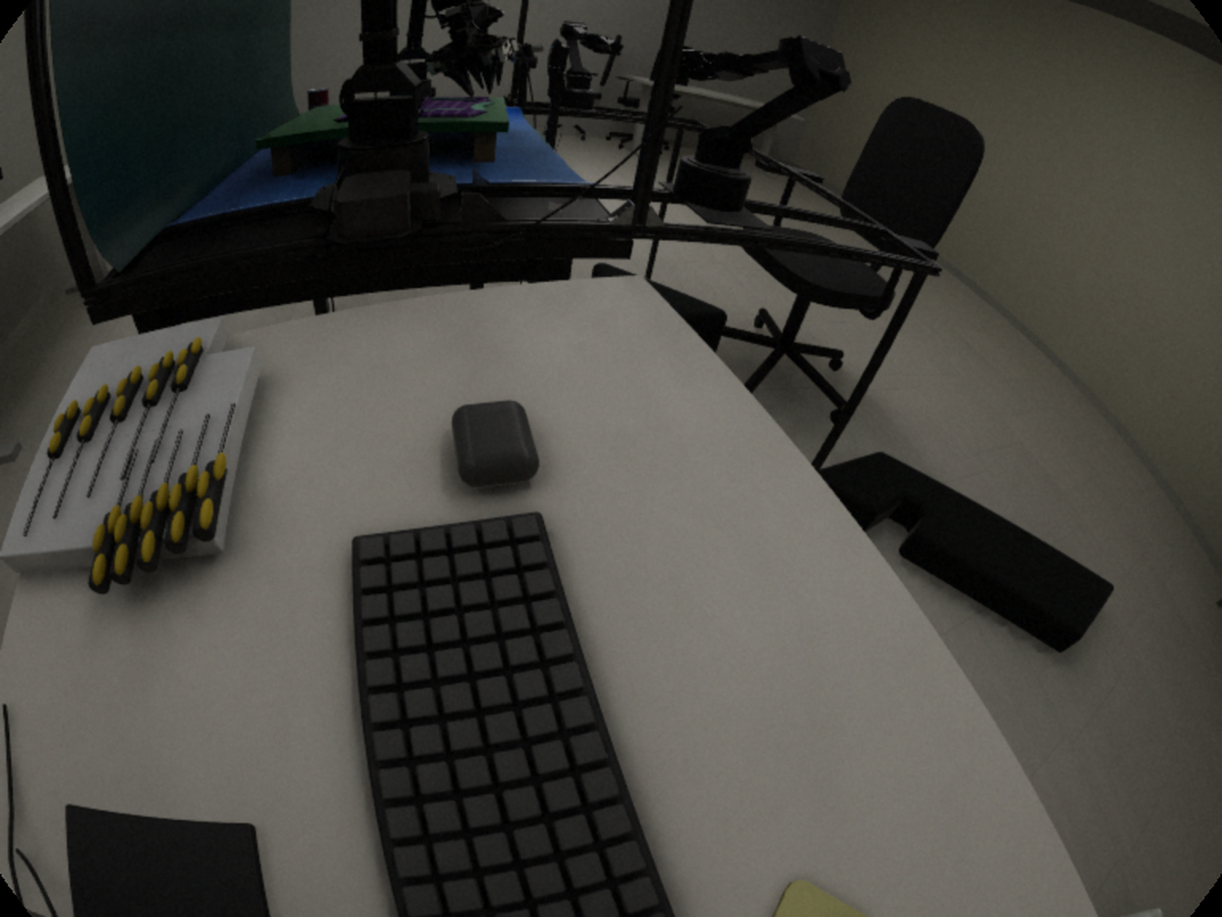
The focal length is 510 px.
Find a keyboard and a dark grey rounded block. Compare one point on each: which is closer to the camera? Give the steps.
Keyboard: pixel (444, 729), depth ≈ 21.1 cm
Dark grey rounded block: pixel (481, 460), depth ≈ 31.6 cm
Comparison: 21.1 < 31.6
Closer to the camera: keyboard
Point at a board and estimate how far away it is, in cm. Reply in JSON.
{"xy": [288, 147], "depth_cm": 68.1}
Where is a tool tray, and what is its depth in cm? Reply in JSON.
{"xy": [59, 540], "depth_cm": 19.9}
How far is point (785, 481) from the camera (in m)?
0.38
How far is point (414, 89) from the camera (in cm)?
47.8
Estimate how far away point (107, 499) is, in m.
0.23
